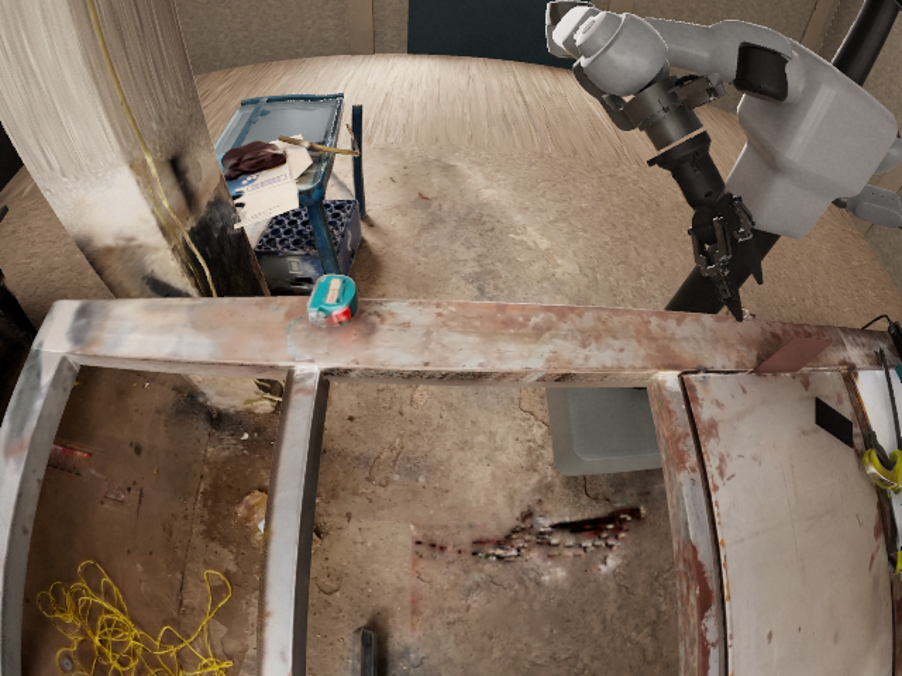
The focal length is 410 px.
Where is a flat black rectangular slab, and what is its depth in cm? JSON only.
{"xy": [833, 424], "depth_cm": 43.7}
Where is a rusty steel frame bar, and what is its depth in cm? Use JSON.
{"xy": [107, 328], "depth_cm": 45.4}
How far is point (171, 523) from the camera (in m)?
1.122
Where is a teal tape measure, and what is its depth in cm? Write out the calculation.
Position in the image: (329, 299)
Edges: (309, 301), (359, 301)
Size in pixels = 359 - 309 = 50 px
True size ≈ 6.1 cm
Depth = focal length · true size / size in pixels = 410 · 6.1 / 50 = 50.0 cm
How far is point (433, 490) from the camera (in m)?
1.306
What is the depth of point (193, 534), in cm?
111.7
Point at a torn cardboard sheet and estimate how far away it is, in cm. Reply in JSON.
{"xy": [271, 189], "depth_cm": 101.2}
